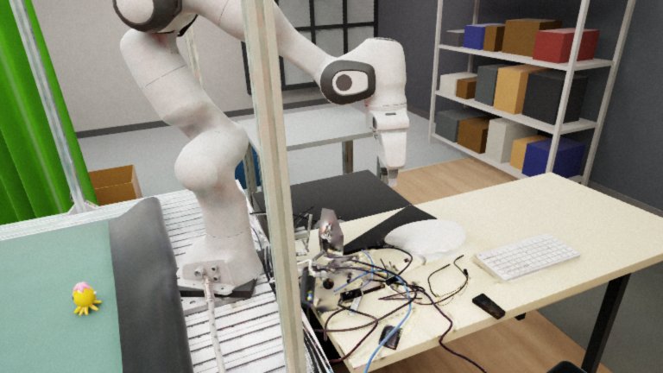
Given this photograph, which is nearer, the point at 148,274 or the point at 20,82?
the point at 148,274

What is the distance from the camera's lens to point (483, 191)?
157.7 cm

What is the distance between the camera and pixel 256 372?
0.832m

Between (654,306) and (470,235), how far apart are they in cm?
137.2

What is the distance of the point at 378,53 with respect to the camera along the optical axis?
796 millimetres

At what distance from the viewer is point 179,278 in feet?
3.458

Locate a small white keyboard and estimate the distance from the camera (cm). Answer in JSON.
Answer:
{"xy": [520, 251], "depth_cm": 119.5}

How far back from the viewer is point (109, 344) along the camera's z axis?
910 millimetres

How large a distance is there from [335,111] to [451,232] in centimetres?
154.9

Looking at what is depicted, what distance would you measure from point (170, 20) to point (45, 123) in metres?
1.749

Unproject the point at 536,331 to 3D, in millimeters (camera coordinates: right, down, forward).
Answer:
(941, 663, 1868)

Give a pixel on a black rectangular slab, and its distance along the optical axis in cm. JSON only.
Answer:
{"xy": [488, 302], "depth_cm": 101.1}

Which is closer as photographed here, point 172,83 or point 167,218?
point 172,83

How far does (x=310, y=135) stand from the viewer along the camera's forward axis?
2214 millimetres

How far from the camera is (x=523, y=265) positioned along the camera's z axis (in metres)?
1.137

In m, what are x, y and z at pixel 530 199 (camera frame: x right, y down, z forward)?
(0.734, 0.049, 1.501)

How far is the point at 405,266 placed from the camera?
1.174 meters

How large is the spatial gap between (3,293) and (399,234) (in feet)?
3.620

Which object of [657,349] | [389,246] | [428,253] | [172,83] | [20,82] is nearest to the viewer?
[172,83]
